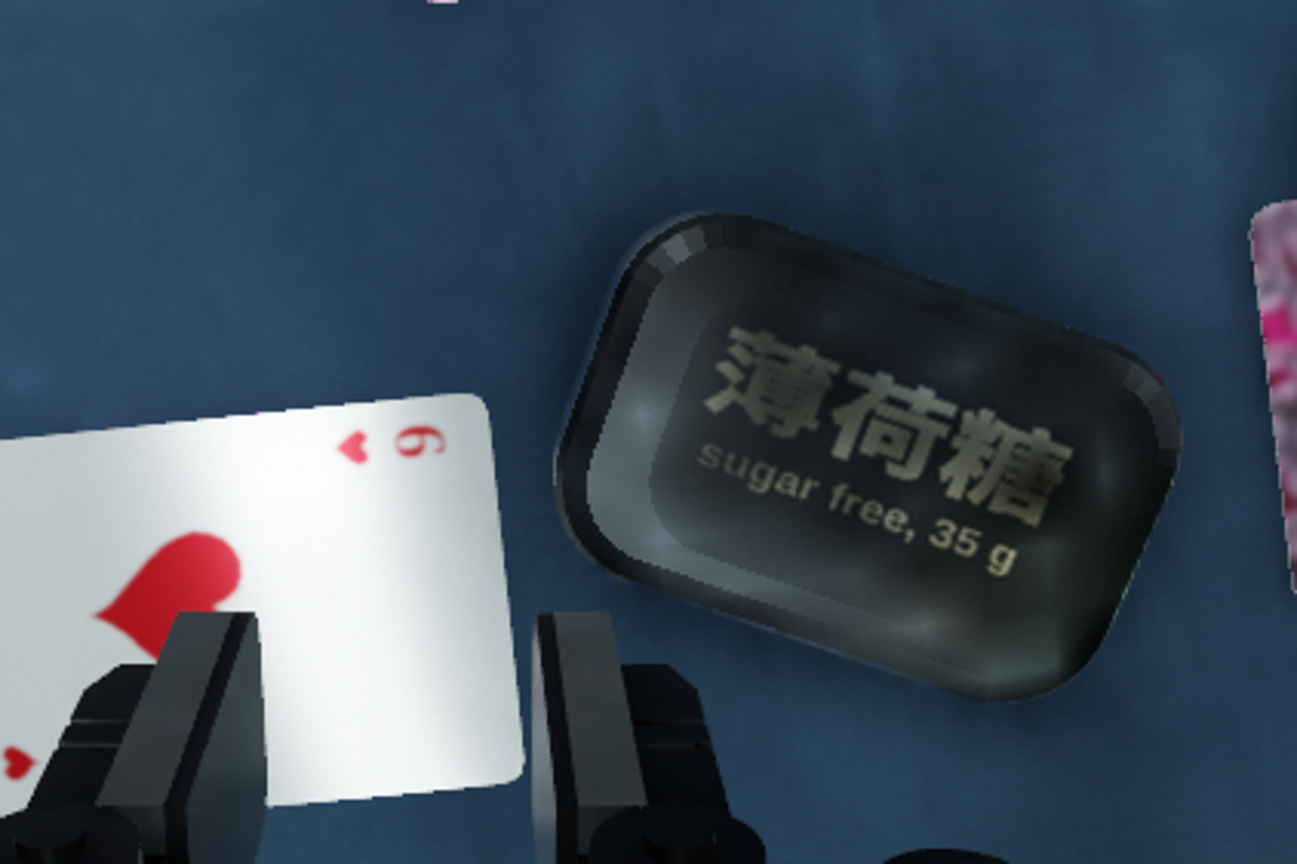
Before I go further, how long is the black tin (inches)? around 2.9 in
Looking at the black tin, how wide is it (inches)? around 1.9 in
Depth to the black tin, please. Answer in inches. around 9.2 in
